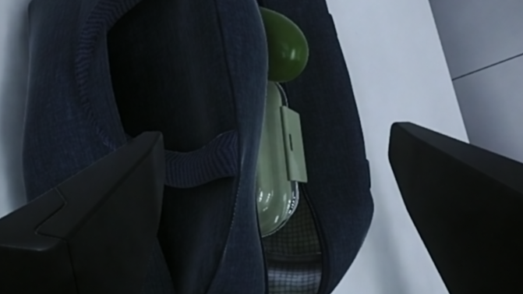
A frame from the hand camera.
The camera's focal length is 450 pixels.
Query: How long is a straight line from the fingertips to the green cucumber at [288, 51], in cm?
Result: The gap is 13.9 cm.
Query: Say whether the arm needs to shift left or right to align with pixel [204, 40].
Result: Left, I think.
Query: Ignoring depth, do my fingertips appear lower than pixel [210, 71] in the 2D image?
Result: Yes.
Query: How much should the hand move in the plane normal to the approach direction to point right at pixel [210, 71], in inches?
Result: Shift 0.8 in left and 0.5 in down.
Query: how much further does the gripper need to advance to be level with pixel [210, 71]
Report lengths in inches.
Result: I'd say 3.8 in.
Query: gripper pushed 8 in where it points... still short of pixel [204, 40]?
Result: no
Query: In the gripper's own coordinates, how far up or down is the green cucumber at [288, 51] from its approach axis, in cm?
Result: Move 1.6 cm down.
